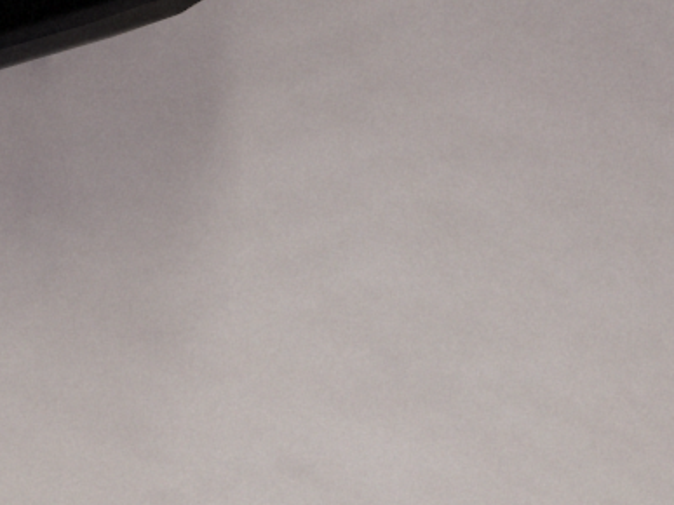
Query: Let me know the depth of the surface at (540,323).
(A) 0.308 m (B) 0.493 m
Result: (A)
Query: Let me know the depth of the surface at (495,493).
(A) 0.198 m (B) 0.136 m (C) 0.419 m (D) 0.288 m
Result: (D)
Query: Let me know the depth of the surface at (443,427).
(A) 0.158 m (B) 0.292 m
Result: (B)
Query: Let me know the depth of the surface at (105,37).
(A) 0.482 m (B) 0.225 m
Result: (B)
